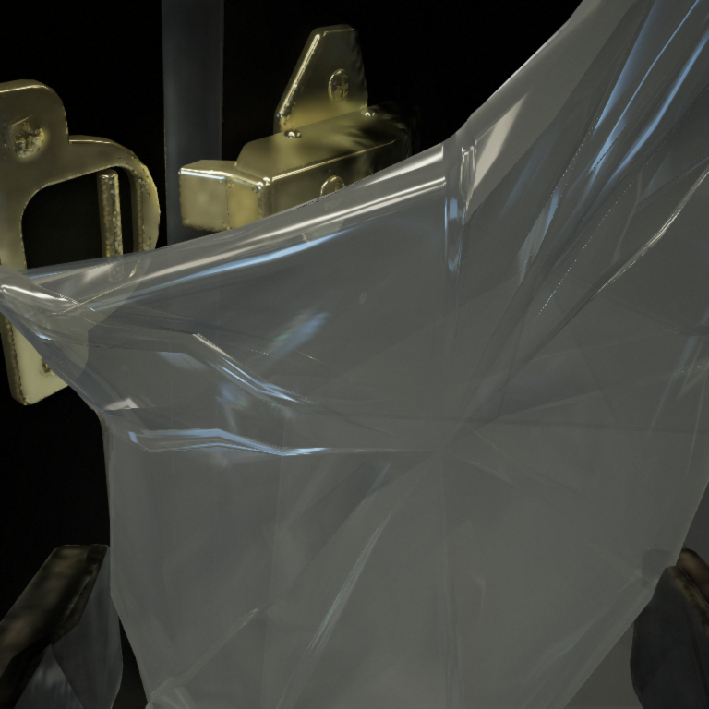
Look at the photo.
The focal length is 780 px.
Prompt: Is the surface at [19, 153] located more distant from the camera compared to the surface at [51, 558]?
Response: yes

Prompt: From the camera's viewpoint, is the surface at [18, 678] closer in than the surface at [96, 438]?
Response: yes

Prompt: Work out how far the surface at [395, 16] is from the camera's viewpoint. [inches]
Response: Its depth is about 8 in.

